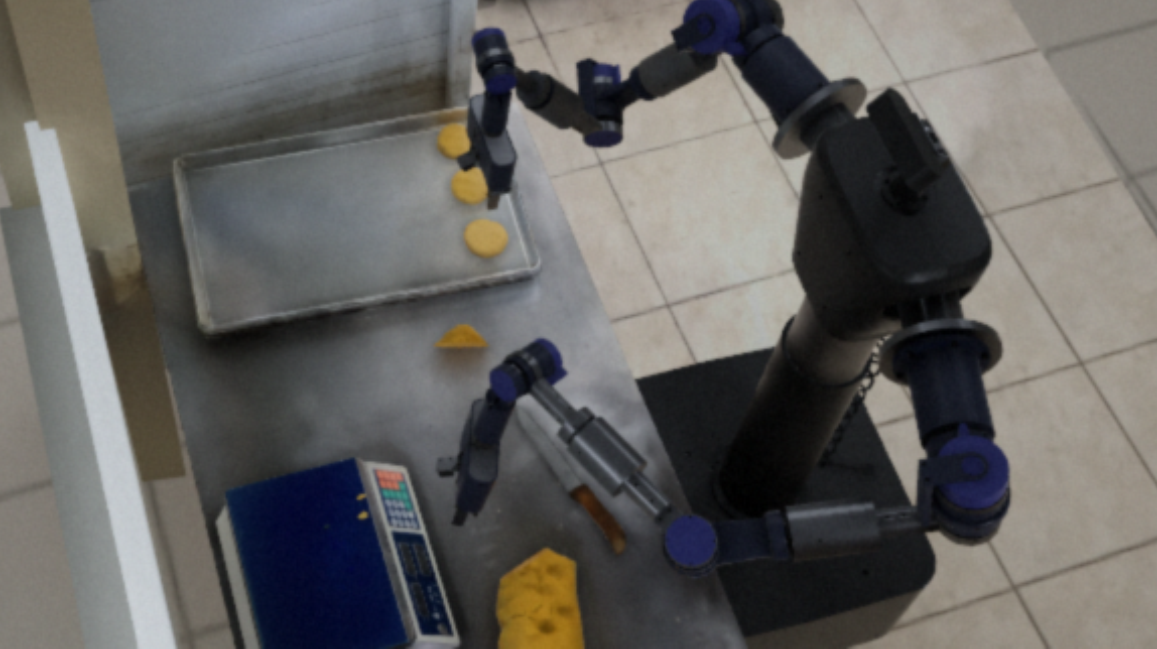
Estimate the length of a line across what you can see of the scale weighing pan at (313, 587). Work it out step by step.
Physical size ≈ 23.8 cm
Edges: (244, 587), (390, 550)
Size in the image = √((390 - 244)² + (587 - 550)²) = 151 px
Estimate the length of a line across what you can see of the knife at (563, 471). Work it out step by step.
Physical size ≈ 29.3 cm
Edges: (518, 415), (624, 548)
Size in the image = √((624 - 518)² + (548 - 415)²) = 170 px
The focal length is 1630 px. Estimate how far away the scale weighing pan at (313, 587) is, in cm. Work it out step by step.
Distance = focal length × physical size / size in the image = 1630 × 23.8 / 151 = 256.9 cm
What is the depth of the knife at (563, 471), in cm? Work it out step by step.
Distance = focal length × physical size / size in the image = 1630 × 29.3 / 170 = 280.9 cm
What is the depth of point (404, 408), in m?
2.860
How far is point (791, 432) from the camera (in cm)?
292.6
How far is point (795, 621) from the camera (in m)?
3.131
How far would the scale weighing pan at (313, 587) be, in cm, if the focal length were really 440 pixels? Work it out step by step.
Distance = focal length × physical size / size in the image = 440 × 23.8 / 151 = 69.4 cm
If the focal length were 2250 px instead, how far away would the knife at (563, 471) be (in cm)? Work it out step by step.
Distance = focal length × physical size / size in the image = 2250 × 29.3 / 170 = 387.8 cm
